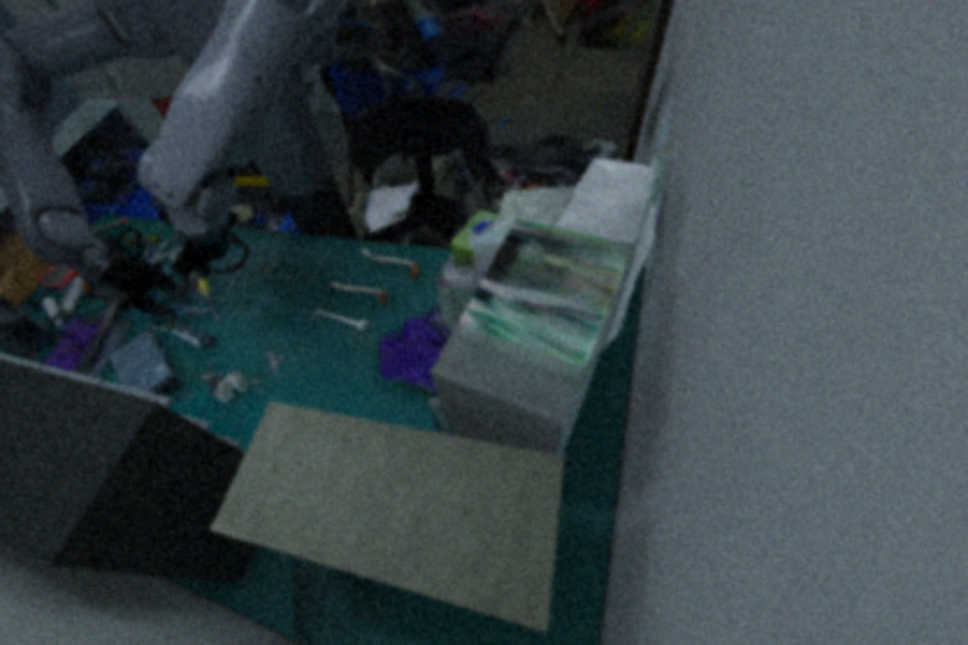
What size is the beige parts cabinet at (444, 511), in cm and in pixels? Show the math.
Physical size: about 32.0 cm
Edges: (246, 451), (556, 545)
Apparent size = sqrt((556 - 246)^2 + (545 - 451)^2) = 324 px
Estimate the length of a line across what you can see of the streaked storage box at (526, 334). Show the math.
Physical size: about 15.2 cm
Edges: (463, 313), (598, 358)
Apparent size = sqrt((598 - 463)^2 + (358 - 313)^2) = 142 px
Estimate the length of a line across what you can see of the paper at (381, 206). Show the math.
Physical size: about 18.6 cm
Edges: (364, 212), (412, 196)
Apparent size = sqrt((412 - 364)^2 + (212 - 196)^2) = 51 px
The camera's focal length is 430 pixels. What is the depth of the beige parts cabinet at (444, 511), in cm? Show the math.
Distance = focal length * physical size / apparent size = 430 * 32.0 / 324 = 42.5 cm
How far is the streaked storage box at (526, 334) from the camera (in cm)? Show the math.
Distance = focal length * physical size / apparent size = 430 * 15.2 / 142 = 46.0 cm
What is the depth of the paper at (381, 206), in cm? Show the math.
Distance = focal length * physical size / apparent size = 430 * 18.6 / 51 = 156.8 cm
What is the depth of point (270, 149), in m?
0.93
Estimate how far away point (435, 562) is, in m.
0.37
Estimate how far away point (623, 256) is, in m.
0.47
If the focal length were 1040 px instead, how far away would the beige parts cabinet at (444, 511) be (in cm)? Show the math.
Distance = focal length * physical size / apparent size = 1040 * 32.0 / 324 = 102.7 cm
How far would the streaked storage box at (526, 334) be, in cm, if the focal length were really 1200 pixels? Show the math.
Distance = focal length * physical size / apparent size = 1200 * 15.2 / 142 = 128.5 cm
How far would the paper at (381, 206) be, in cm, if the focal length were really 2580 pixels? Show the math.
Distance = focal length * physical size / apparent size = 2580 * 18.6 / 51 = 940.9 cm
